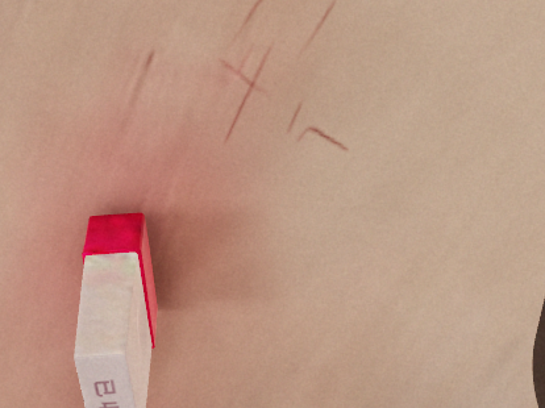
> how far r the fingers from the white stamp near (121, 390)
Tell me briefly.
It's 0.167 m.
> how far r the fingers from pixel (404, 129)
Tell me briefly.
It's 0.207 m.
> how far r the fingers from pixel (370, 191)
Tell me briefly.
It's 0.213 m.
